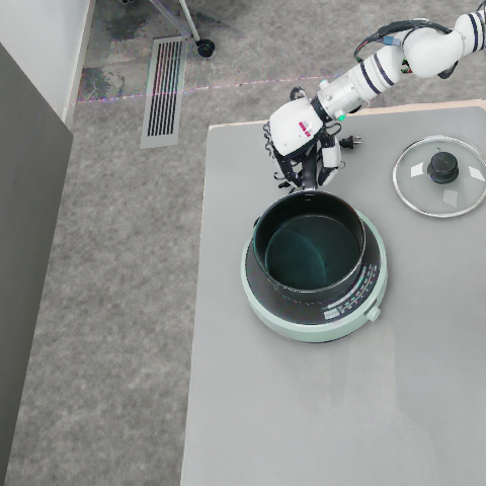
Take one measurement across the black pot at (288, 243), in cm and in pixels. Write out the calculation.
Actual span ≈ 19.1 cm
Edges: (256, 261), (350, 205)
Apparent span = √((350 - 256)² + (261 - 205)²) = 109 px
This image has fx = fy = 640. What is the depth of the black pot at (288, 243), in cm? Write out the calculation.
Depth = focal length × actual span / apparent span = 640 × 19.1 / 109 = 112.1 cm
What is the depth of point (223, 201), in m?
1.335
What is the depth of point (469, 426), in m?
1.062
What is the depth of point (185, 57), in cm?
259.9
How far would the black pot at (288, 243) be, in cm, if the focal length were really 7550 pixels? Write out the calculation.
Depth = focal length × actual span / apparent span = 7550 × 19.1 / 109 = 1323.0 cm
